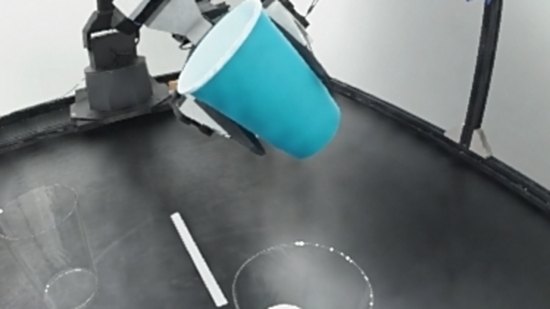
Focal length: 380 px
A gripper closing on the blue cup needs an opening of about 0.073 m.
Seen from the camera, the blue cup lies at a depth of 0.255 m.
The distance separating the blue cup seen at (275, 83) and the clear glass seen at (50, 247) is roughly 0.203 m.
